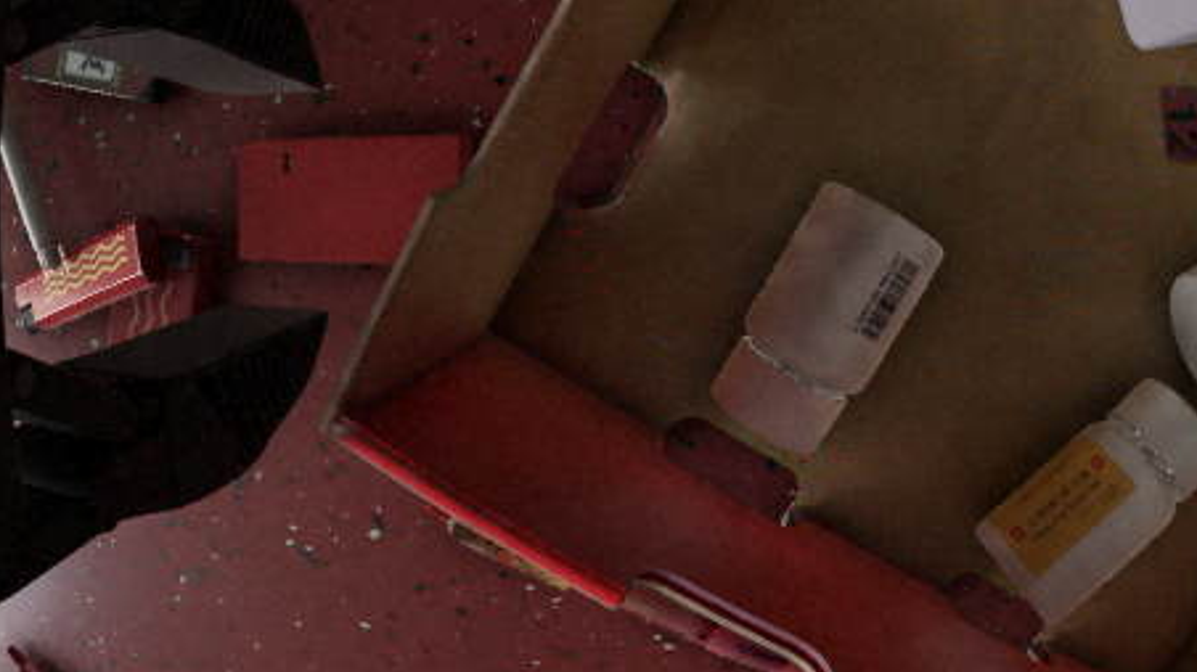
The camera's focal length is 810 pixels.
i wonder if the small white pill bottle located at 843,247 is wider than 5 centimeters no
What's the distance from my viewpoint to the small white pill bottle located at 843,247? 17.3 centimeters
